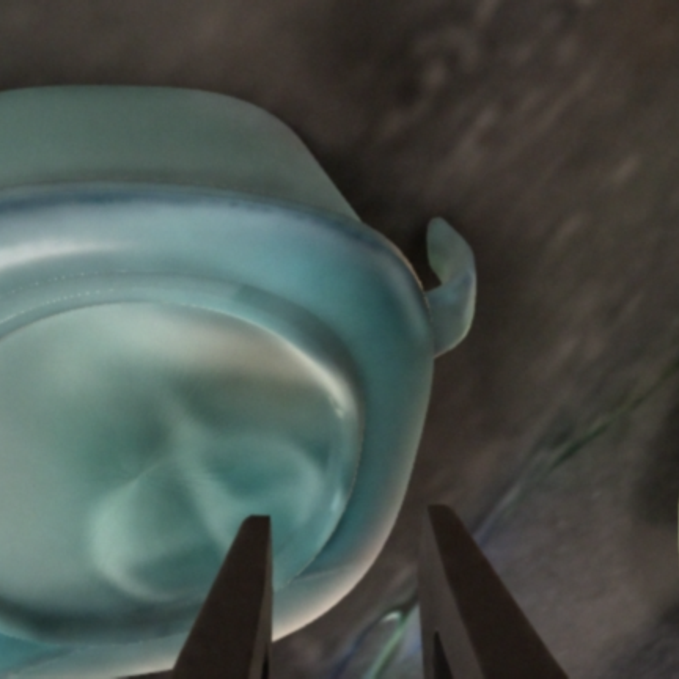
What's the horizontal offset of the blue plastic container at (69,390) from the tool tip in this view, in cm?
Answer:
left: 5.2 cm
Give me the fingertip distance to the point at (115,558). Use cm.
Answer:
~10.2 cm
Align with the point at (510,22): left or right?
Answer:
right
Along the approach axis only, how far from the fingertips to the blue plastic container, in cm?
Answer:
~5.6 cm
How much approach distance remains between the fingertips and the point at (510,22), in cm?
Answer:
~16.3 cm
